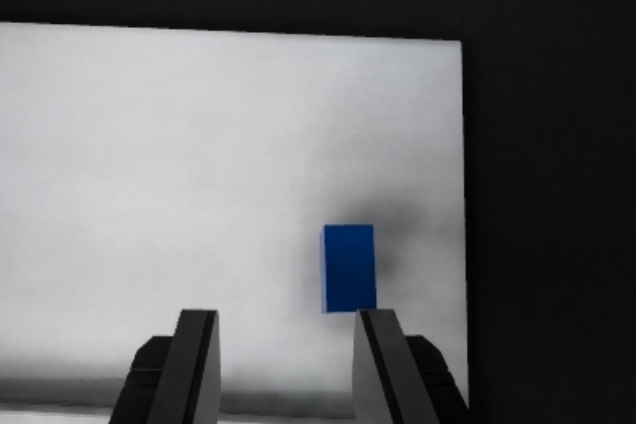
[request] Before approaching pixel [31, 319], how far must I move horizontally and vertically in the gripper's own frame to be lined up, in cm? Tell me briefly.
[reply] Shift 7.0 centimeters left and 2.0 centimeters down.
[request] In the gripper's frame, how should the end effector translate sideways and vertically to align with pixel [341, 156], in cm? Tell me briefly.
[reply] The gripper should go 1.8 centimeters right and 2.0 centimeters up.
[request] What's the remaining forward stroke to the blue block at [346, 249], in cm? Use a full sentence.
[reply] Ignoring sideways offset, the blue block at [346, 249] is ahead of the fingertips along the tool axis by 3.7 centimeters.
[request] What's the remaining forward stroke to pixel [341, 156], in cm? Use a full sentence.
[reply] Ignoring sideways offset, pixel [341, 156] is ahead of the fingertips along the tool axis by 7.6 centimeters.
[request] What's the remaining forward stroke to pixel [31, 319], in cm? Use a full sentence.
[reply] Ignoring sideways offset, pixel [31, 319] is ahead of the fingertips along the tool axis by 5.2 centimeters.
